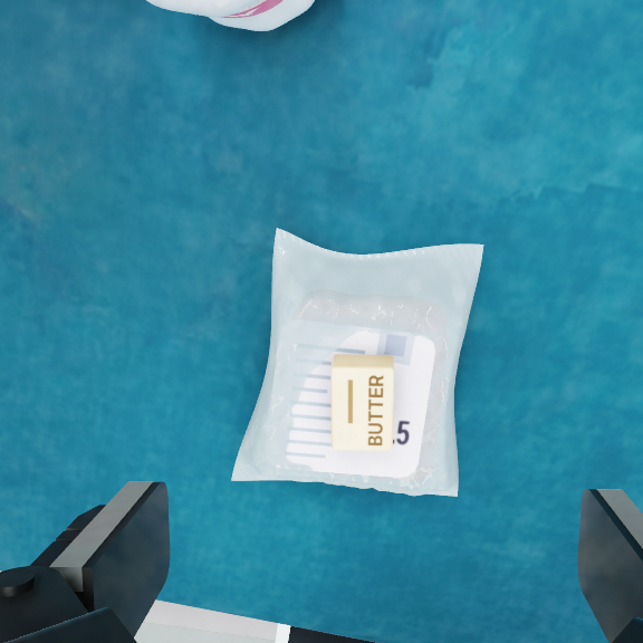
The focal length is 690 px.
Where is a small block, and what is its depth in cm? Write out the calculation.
Pixel: (372, 412)
Edge pixels: (362, 354), (362, 450)
Apparent size = 450 - 354 = 96 px
Physical size ≈ 4.1 cm
Distance from the camera = focal length × physical size / apparent size = 690 × 4.1 / 96 = 29.5 cm
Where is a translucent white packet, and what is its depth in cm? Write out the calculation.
Pixel: (419, 319)
Edge pixels: (344, 485), (368, 254)
Apparent size = √((368 - 344)² + (485 - 254)²) = 232 px
Physical size ≈ 10.6 cm
Distance from the camera = focal length × physical size / apparent size = 690 × 10.6 / 232 = 31.5 cm
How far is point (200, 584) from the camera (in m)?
0.380
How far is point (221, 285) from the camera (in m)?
0.323
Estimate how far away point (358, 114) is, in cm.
29.6
